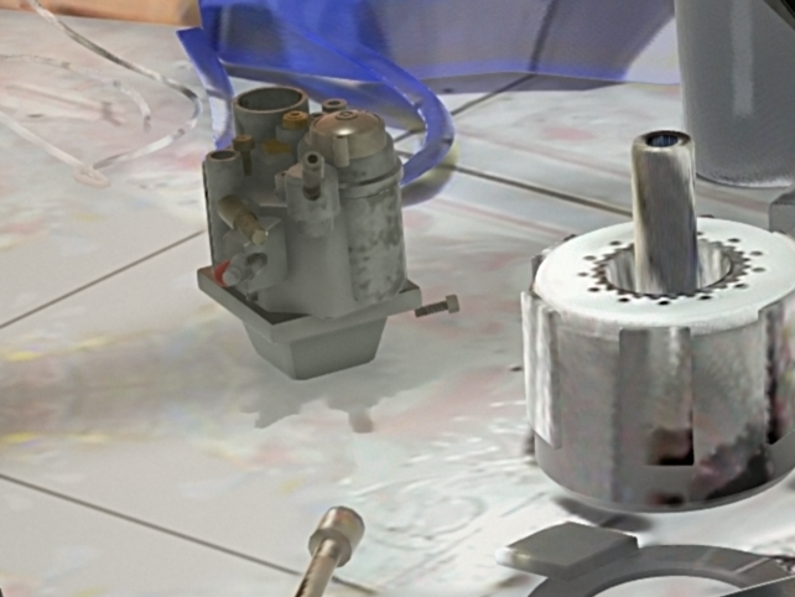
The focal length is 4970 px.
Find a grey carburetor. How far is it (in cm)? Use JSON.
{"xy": [302, 271], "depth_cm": 171.3}
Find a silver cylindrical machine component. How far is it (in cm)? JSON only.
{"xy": [706, 396], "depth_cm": 160.7}
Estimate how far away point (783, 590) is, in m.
1.546
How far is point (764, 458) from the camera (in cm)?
162.8
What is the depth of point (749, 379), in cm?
161.1
